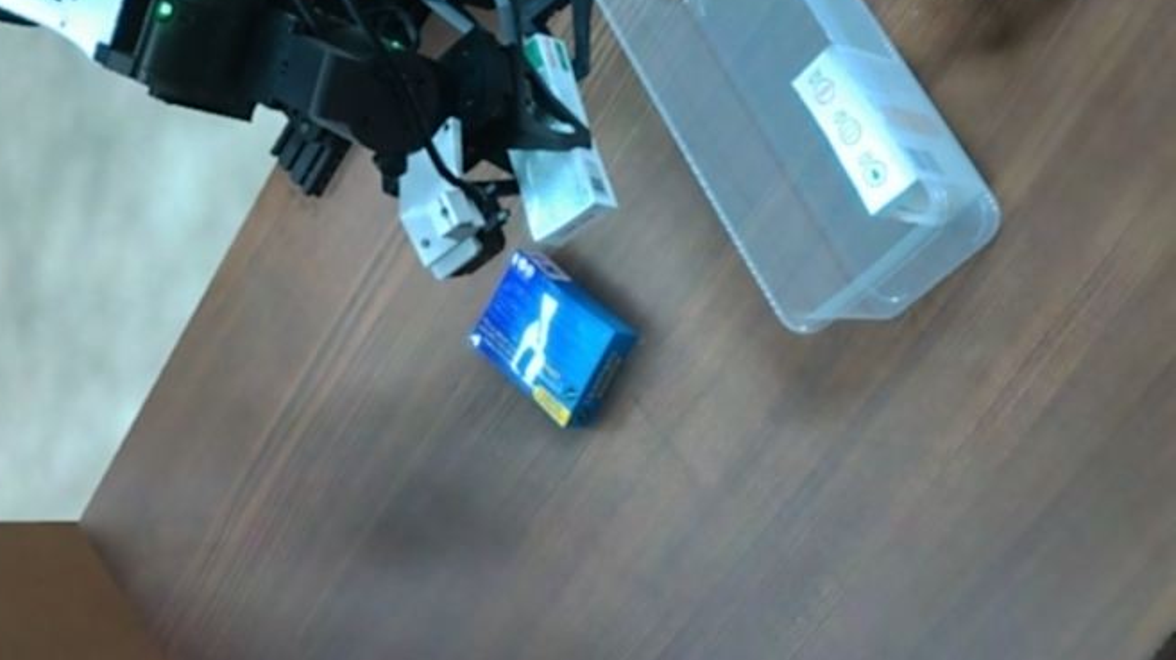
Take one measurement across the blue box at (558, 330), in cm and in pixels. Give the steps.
True size ≈ 8.1 cm
Opposite edges: (516, 380), (588, 296)
Size in pixels = √((588 - 516)² + (380 - 296)²) = 111 px
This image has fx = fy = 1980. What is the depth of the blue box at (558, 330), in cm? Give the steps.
Depth = focal length × true size / size in pixels = 1980 × 8.1 / 111 = 144.5 cm
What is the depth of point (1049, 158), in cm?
120.9
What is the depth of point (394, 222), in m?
1.580
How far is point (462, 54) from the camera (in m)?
1.150
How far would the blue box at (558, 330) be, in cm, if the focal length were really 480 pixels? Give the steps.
Depth = focal length × true size / size in pixels = 480 × 8.1 / 111 = 35.0 cm
